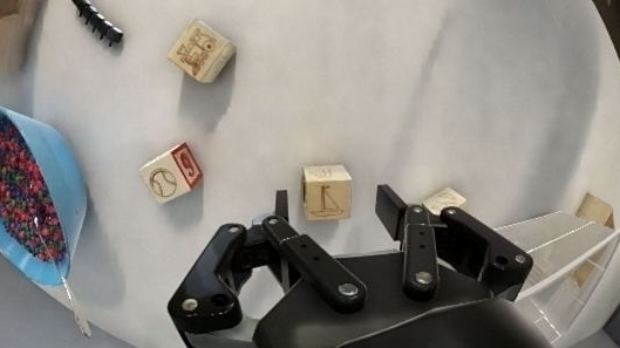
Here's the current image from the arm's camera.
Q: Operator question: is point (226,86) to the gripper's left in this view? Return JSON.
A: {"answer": true}
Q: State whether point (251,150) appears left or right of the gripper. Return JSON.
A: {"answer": "left"}
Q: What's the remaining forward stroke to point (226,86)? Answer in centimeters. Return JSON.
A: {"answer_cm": 2.8}
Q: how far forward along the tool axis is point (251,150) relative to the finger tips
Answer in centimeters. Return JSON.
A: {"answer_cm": 2.9}
